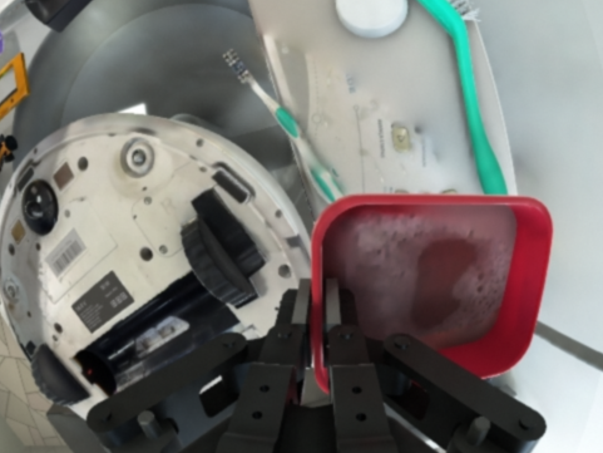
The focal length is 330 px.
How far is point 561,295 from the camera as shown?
1.227 ft

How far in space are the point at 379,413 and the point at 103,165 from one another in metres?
0.242

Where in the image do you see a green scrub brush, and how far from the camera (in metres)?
(490, 163), 0.248 metres

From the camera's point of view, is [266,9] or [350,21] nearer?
[350,21]

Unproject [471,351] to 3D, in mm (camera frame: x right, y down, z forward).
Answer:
(96, 72, 161)

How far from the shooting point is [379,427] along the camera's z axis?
2.52 inches

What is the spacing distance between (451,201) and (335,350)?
0.242 ft

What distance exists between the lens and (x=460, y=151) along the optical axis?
26.8 cm

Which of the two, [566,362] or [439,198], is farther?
[566,362]

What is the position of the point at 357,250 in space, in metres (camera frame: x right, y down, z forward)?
(0.025, 0.010, 0.143)

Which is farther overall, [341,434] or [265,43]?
[265,43]

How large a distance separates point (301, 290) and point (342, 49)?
0.231m

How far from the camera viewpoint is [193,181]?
22.1 cm

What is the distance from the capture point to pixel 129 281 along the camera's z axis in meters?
0.238

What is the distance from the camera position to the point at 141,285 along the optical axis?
239 mm

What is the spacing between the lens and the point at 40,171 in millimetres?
216

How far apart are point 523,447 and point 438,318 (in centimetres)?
10.5

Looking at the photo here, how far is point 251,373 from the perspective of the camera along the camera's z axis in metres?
0.083
